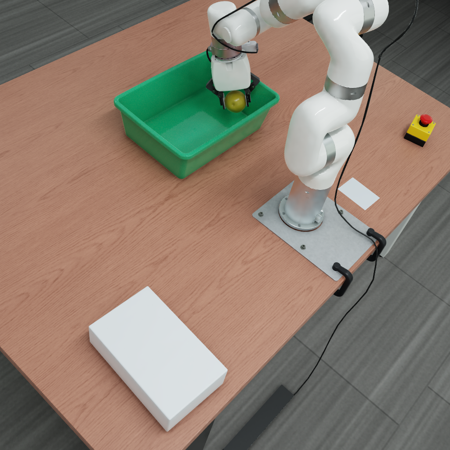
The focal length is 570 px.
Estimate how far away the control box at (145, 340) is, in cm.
120.7
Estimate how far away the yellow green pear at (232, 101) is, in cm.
165.6
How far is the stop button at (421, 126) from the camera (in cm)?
182.4
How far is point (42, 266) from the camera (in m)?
1.35
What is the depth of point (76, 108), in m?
1.70
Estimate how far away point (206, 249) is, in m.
1.45
